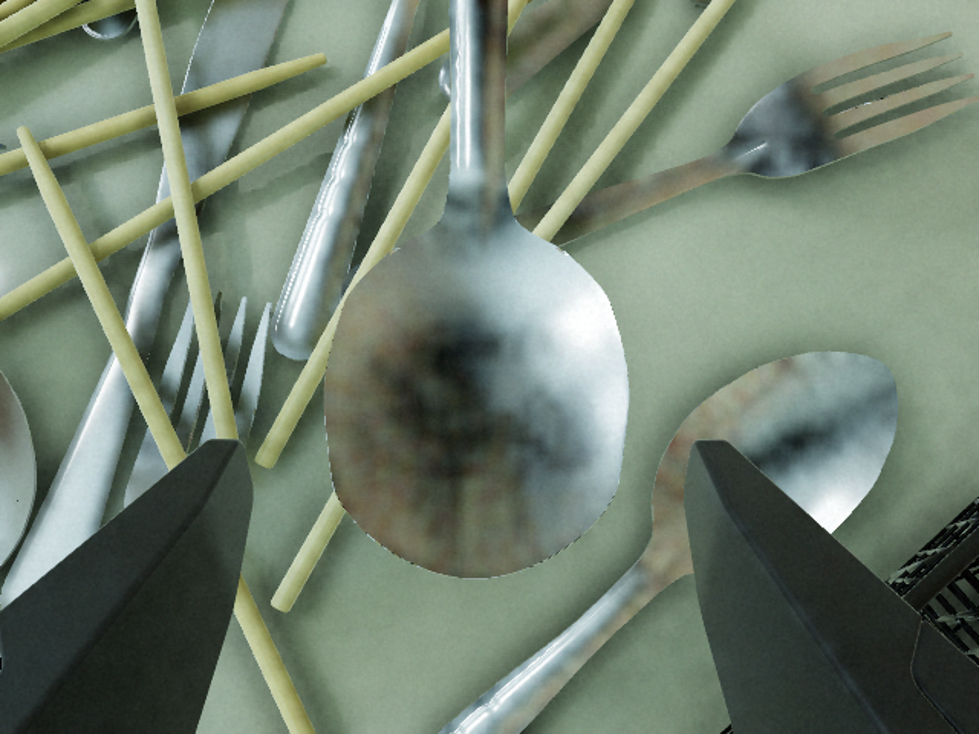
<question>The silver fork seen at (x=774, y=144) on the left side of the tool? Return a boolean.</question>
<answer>false</answer>
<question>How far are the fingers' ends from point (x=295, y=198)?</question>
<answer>135 mm</answer>
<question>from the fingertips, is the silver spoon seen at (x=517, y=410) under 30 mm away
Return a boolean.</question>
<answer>true</answer>
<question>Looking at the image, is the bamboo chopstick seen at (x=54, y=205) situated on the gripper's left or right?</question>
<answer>left</answer>
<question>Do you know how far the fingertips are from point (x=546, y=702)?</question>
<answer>103 mm</answer>
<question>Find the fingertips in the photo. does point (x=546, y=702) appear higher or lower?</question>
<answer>lower</answer>
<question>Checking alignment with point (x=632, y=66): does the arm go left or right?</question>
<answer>right</answer>
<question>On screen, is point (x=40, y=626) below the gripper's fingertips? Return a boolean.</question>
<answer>true</answer>
